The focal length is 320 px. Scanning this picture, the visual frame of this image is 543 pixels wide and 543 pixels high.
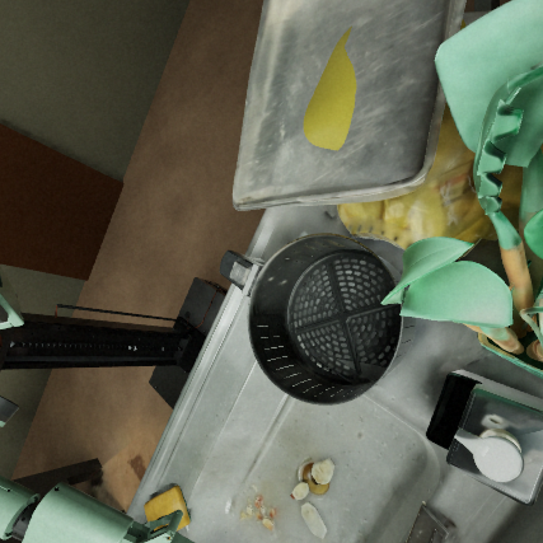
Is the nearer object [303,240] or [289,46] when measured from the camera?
[303,240]

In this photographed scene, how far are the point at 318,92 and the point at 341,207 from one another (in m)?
0.158

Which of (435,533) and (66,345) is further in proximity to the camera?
(66,345)

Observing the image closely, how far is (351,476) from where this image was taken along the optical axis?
527 millimetres

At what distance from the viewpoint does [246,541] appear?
23.07 inches

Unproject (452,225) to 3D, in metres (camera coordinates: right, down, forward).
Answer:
(0.214, -0.049, 0.392)

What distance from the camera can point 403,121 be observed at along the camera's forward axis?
401 mm

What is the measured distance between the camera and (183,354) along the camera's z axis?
123.8cm

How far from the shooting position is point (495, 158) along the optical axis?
18.0cm

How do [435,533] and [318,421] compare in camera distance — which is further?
[318,421]

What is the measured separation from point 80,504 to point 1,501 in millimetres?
82

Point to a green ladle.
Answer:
(476,302)

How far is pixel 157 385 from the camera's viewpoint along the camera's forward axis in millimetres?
1353

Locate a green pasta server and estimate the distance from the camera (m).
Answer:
[495,118], 0.178 m

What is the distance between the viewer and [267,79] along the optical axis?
51.1cm

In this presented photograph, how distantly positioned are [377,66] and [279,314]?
0.358 m

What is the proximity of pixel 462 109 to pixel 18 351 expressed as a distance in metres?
1.057

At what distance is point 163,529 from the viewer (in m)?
0.321

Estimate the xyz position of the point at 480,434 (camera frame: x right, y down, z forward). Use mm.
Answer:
(185, 146, 266)

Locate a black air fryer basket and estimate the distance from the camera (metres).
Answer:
[276, 308], 0.524 metres
